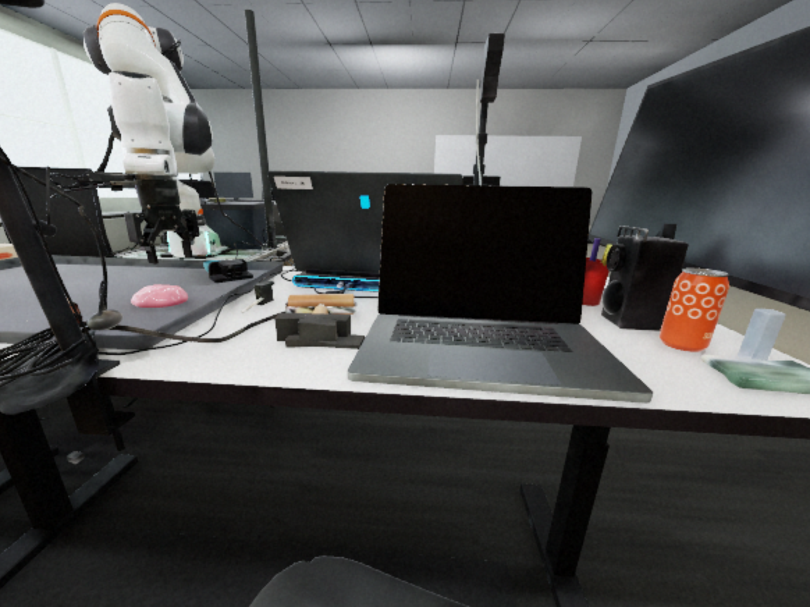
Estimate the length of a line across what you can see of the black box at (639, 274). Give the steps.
Physical span: about 16.1 cm
Endpoints: (622, 328), (652, 236)
Span in the image = sqrt((652 - 622)^2 + (328 - 236)^2) = 97 px
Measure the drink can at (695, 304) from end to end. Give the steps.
Physical span: about 13.2 cm
Endpoints: (682, 350), (706, 268)
Span in the image = sqrt((706 - 682)^2 + (350 - 268)^2) = 85 px
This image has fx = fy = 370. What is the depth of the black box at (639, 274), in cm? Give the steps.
Distance from the camera = focal length * physical span / span in the image = 370 * 16.1 / 97 = 61.4 cm
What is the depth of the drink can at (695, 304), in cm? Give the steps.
Distance from the camera = focal length * physical span / span in the image = 370 * 13.2 / 85 = 57.5 cm
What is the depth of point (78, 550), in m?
1.06
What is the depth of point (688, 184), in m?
0.74
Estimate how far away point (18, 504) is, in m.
1.22
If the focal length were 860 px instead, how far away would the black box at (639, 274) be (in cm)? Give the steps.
Distance from the camera = focal length * physical span / span in the image = 860 * 16.1 / 97 = 142.7 cm
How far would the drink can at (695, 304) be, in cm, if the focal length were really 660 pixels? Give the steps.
Distance from the camera = focal length * physical span / span in the image = 660 * 13.2 / 85 = 102.5 cm
